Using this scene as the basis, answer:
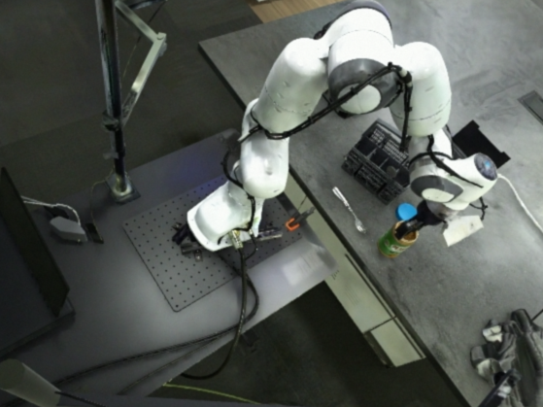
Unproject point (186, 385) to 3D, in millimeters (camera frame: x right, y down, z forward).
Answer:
(-387, 822, 1990)

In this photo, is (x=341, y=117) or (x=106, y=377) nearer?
(x=106, y=377)

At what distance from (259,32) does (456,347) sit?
1343 millimetres

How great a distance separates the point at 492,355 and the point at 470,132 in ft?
2.719

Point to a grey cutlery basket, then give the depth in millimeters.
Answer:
[368,159], 1452 millimeters

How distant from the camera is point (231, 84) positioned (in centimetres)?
163.2

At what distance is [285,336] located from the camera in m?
2.208

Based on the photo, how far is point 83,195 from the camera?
1280mm

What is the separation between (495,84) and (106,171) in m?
1.954

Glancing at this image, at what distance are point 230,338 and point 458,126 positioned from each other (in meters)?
1.247

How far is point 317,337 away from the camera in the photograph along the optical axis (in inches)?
88.43

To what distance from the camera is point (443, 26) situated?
6.937 feet

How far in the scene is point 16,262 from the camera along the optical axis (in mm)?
1080

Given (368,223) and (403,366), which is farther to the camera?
(403,366)

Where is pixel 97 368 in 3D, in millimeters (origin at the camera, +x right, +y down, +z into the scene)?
(-422, 401, 1058)

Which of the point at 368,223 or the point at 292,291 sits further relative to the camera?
the point at 368,223

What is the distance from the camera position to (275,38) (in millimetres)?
1808

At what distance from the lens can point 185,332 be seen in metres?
1.163
